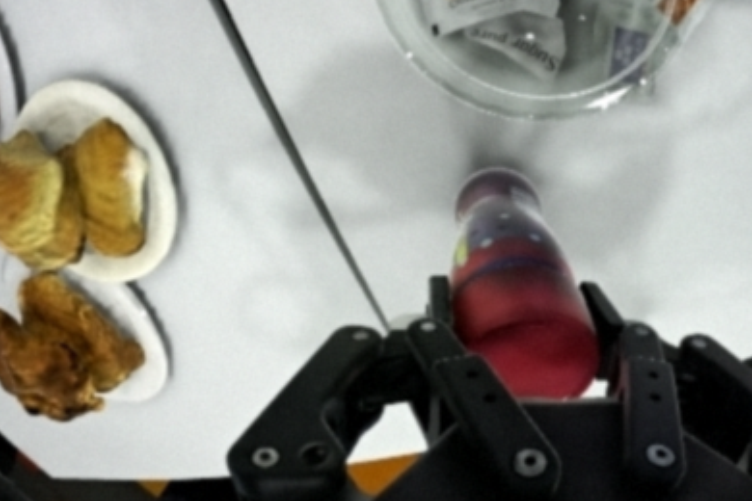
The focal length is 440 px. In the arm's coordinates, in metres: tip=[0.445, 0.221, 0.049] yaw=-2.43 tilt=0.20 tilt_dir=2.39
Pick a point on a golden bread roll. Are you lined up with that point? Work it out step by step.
Golden bread roll: pixel (24, 226)
Going straight down, the gripper lands at: (491, 208)
Gap right in the picture: about -0.261 m
Gap up in the picture: about 0.025 m (measured parallel to the ground, though from here the point appears below the landing spot)
Picture right, in the arm's axes = (cos(yaw), sin(yaw)) = (cos(-2.43), sin(-2.43)) = (-0.757, -0.653)
Picture up, in the arm's axes = (-sin(yaw), cos(yaw)) = (0.653, -0.757)
Move = gap right * picture right + gap up * picture up = -0.261 * (-0.757, -0.653) + 0.025 * (0.653, -0.757) = (0.214, 0.152) m
Goal = tip + move = (0.445, 0.221) + (0.214, 0.152) = (0.659, 0.373) m
Length of the move = sqrt(0.214^2 + 0.152^2) = 0.262 m
Lined up (within 0.02 m)? 0.262 >= 0.02, so no
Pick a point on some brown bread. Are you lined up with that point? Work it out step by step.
Brown bread: pixel (20, 357)
Going straight down, the gripper lands at: (491, 208)
Gap right in the picture: about -0.333 m
Gap up in the picture: about -0.076 m
Picture right, in the arm's axes = (cos(yaw), sin(yaw)) = (cos(-2.43), sin(-2.43)) = (-0.757, -0.653)
Picture up, in the arm's axes = (-sin(yaw), cos(yaw)) = (0.653, -0.757)
Move = gap right * picture right + gap up * picture up = -0.333 * (-0.757, -0.653) + (-0.076) * (0.653, -0.757) = (0.202, 0.275) m
Goal = tip + move = (0.445, 0.221) + (0.202, 0.275) = (0.647, 0.496) m
Length of the move = sqrt(0.202^2 + 0.275^2) = 0.341 m
Lined up (within 0.02 m)? 0.341 >= 0.02, so no
